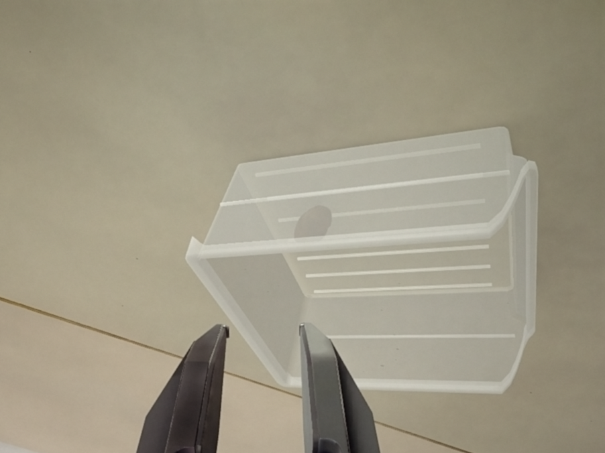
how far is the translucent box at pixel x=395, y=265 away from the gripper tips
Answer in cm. 8.4 cm
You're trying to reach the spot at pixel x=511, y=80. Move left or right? right
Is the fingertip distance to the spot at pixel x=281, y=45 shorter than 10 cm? yes
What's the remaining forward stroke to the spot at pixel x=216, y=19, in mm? 40 mm
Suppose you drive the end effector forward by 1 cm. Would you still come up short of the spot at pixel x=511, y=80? yes
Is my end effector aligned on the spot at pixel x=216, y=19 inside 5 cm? no
